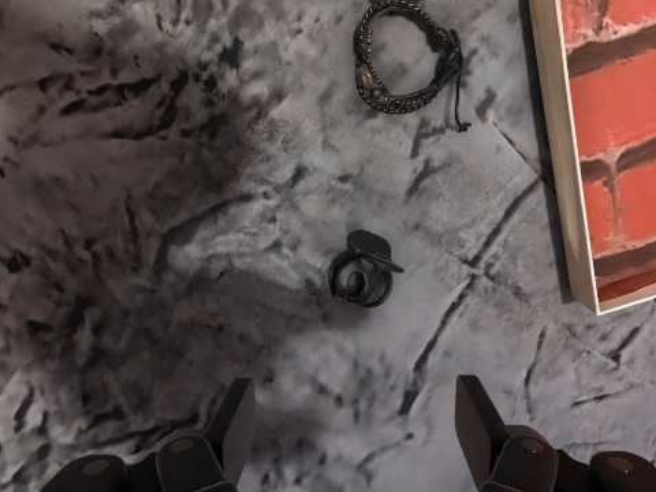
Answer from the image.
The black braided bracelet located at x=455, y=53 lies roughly 22.6 centimeters from the fingertips.
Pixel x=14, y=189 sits 28.6 centimeters from the gripper's fingertips.
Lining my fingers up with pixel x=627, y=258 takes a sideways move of 22.2 centimeters to the right.
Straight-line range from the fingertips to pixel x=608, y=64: 29.1 centimeters.
